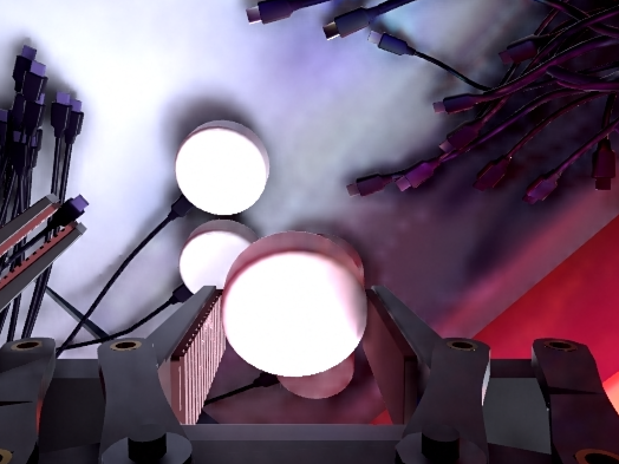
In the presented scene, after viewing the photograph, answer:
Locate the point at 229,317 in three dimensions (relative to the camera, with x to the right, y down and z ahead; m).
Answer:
(-0.026, 0.028, 0.176)

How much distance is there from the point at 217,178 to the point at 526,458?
227 mm

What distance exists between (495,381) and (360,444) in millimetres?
38

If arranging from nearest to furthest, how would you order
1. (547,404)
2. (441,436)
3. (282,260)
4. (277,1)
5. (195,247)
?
(441,436)
(547,404)
(282,260)
(277,1)
(195,247)

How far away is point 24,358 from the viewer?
100 mm

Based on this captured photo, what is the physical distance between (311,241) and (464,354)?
0.08 meters

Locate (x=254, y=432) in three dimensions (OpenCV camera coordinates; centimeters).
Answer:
(-0.8, 3.0, 8.1)

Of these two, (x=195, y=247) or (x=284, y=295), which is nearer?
(x=284, y=295)

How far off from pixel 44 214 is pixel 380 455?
21.7 centimetres

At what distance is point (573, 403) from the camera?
0.08 metres

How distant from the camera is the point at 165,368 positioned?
113 mm

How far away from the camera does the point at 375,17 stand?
0.25m

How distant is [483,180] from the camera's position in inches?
11.06

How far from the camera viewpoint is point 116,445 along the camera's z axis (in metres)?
0.07

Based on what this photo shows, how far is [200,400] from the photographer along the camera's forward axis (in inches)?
5.42

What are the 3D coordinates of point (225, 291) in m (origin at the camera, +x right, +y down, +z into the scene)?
(-0.027, 0.019, 0.174)

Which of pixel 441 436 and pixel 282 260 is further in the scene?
pixel 282 260

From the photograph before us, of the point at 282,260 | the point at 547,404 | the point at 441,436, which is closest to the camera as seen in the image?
the point at 441,436

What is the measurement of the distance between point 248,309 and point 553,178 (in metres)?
0.18

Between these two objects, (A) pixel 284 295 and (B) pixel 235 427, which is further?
(A) pixel 284 295

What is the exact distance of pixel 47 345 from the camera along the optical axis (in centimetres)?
10.6

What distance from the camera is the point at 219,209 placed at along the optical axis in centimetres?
28.8
